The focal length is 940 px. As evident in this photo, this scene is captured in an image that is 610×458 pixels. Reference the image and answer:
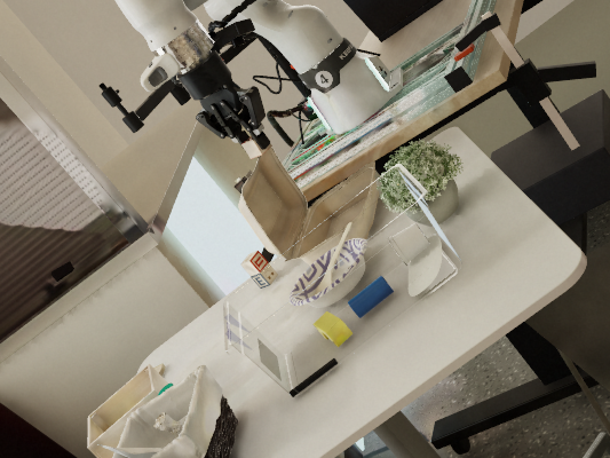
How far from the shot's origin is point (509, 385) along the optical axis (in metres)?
2.319

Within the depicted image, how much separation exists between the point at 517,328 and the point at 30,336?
1127mm

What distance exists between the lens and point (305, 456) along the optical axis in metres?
1.098

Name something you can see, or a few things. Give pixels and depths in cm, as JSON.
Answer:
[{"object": "wooden block", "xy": [254, 262], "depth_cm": 167.8}]

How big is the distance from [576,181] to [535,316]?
3.573 ft

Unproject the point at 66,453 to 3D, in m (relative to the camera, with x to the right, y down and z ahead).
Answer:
(-0.584, 0.552, 2.328)

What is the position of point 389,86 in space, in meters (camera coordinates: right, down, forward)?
(0.168, -0.282, 1.859)

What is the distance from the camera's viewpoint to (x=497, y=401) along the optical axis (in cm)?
212.7

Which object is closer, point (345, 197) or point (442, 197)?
point (442, 197)

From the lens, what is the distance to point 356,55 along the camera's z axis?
1.823 metres

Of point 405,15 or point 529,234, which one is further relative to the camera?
point 405,15

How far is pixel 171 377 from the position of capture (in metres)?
1.651

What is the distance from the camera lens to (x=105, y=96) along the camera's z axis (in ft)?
6.660

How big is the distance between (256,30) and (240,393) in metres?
0.747

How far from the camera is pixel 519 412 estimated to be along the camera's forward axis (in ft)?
6.785

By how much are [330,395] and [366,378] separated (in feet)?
0.194

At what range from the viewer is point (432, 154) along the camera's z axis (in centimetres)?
136.7
